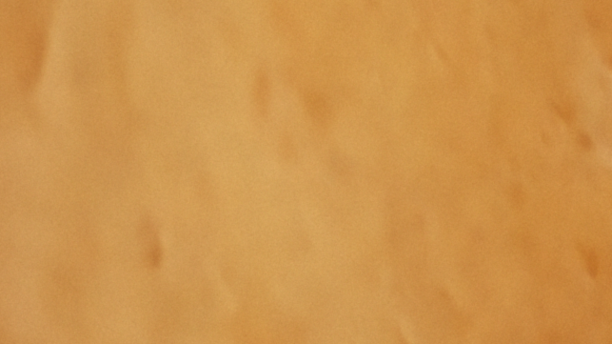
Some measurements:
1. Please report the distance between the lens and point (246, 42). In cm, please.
Close to 22.5 centimetres.
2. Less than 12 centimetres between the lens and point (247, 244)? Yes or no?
no
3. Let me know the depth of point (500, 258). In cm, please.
I'd say 26.9 centimetres.
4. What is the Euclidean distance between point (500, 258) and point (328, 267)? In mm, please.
Straight line: 61 millimetres.
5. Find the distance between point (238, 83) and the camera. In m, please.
I'd say 0.224 metres.
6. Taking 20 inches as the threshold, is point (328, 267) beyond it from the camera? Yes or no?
no
